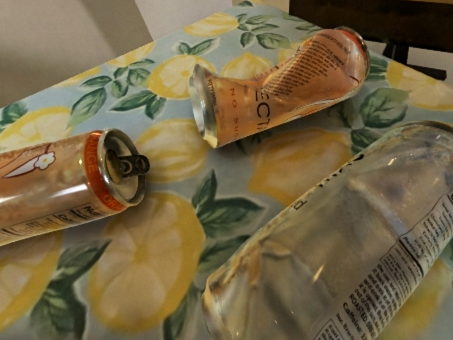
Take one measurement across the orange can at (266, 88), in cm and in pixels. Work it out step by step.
Actual size ≈ 15.2 cm
Opposite edges: (193, 109), (370, 61)
Apparent size = √((370 − 193)² + (109 − 61)²) = 183 px
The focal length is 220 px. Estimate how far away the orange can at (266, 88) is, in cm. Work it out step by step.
Depth = focal length × actual size ÷ apparent size = 220 × 15.2 ÷ 183 = 18.3 cm
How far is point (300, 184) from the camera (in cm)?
16.4
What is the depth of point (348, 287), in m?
0.09
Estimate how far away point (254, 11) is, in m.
0.33
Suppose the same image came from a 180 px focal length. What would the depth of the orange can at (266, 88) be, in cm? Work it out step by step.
Depth = focal length × actual size ÷ apparent size = 180 × 15.2 ÷ 183 = 15.0 cm
